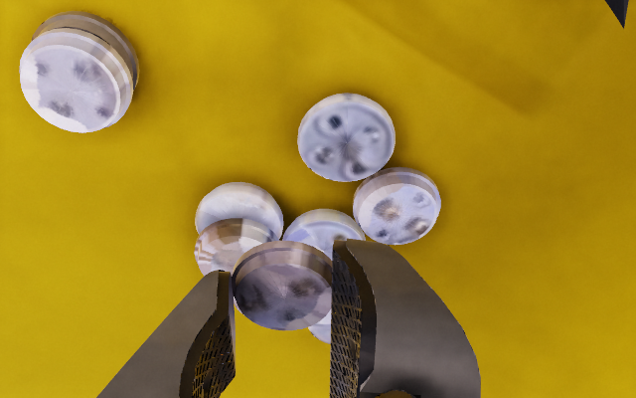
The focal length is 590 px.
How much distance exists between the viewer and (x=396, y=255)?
0.357 ft

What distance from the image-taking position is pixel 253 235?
16.9 cm

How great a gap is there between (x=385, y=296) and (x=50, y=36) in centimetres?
9.6

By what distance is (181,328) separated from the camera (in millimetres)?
118

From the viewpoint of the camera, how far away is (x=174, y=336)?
0.116 m

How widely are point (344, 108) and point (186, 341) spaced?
0.228 feet

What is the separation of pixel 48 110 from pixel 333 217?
8.1cm

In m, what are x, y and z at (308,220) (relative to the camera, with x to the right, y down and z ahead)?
(-0.003, 0.006, 0.173)

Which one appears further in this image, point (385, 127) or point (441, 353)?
point (385, 127)

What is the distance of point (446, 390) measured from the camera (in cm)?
9.7

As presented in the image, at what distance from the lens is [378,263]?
0.106 m

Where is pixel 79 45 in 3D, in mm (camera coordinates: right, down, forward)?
(-54, -35, 133)

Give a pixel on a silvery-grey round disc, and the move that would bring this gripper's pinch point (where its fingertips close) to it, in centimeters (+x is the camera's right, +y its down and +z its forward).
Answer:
[298, 298], offset (0.3, 0.4, -0.5)

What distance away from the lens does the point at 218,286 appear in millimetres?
128

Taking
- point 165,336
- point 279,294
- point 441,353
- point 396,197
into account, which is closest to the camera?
point 441,353

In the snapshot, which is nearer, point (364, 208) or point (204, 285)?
point (204, 285)

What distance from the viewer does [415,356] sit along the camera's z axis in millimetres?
95

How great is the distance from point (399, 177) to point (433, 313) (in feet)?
0.240
